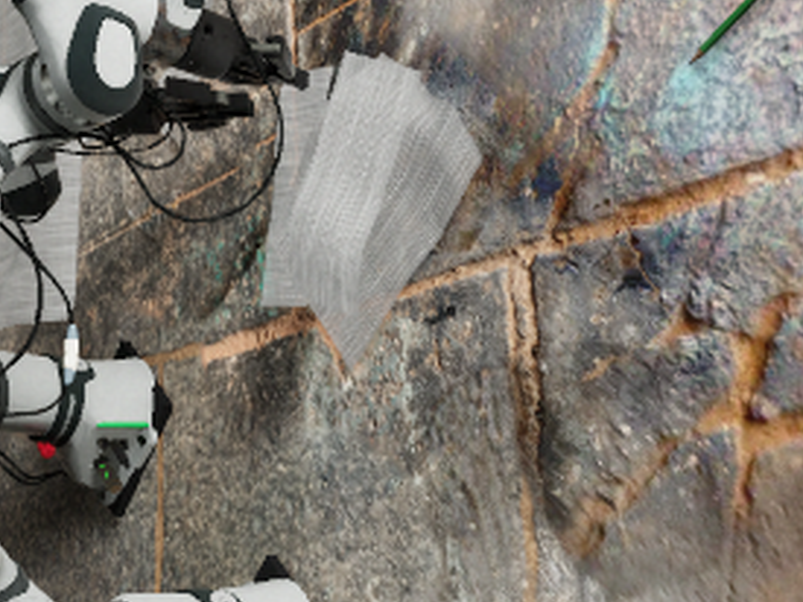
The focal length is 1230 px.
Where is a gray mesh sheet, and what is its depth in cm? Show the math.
Position in the image: (427, 176)
Edge pixels: (333, 344), (455, 112)
Size in the image = sqrt((455 - 333)^2 + (344 - 112)^2) = 262 px
Actual size ≈ 31.6 cm
Distance = focal length * actual size / size in the image = 1230 * 31.6 / 262 = 148.4 cm
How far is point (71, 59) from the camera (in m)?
1.253
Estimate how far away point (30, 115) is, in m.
1.325
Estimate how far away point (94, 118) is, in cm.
129.5
